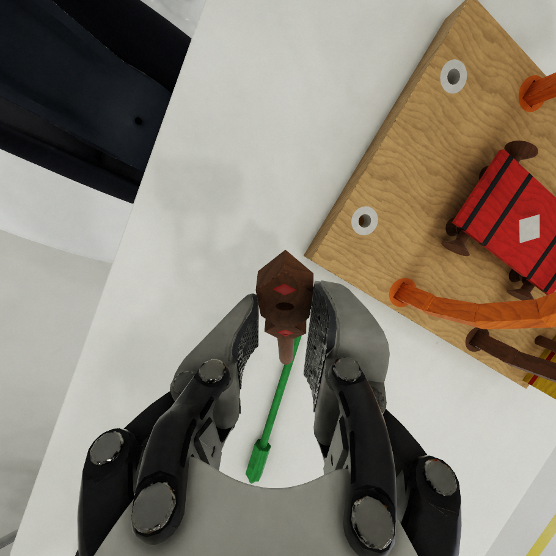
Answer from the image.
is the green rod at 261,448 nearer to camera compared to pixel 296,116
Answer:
No.
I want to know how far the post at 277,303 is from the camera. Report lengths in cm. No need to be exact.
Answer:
13 cm from the camera.
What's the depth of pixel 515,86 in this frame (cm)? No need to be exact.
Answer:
The depth is 22 cm.
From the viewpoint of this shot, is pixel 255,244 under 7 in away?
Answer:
No.
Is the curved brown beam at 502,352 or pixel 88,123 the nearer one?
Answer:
Looks like the curved brown beam at 502,352.
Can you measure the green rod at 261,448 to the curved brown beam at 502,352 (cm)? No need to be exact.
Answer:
About 25 cm apart.
